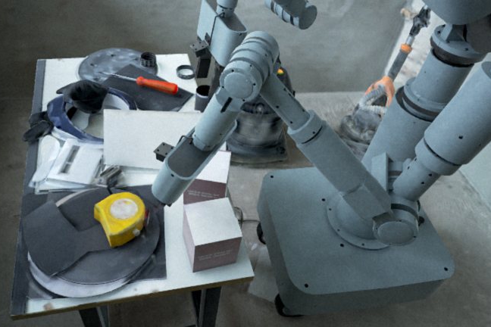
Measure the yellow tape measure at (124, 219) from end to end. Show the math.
Physical size ≈ 9.1 cm
Edge pixels: (111, 195), (134, 236)
Apparent size = √((134 − 111)² + (236 − 195)²) = 47 px
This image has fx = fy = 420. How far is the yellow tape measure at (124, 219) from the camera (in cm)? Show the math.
Depth = focal length × physical size ÷ apparent size = 420 × 9.1 ÷ 47 = 81.3 cm
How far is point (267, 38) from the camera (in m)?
0.543
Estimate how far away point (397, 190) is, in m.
0.663
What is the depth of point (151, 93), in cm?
110.3
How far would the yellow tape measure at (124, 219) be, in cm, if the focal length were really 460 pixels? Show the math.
Depth = focal length × physical size ÷ apparent size = 460 × 9.1 ÷ 47 = 89.1 cm
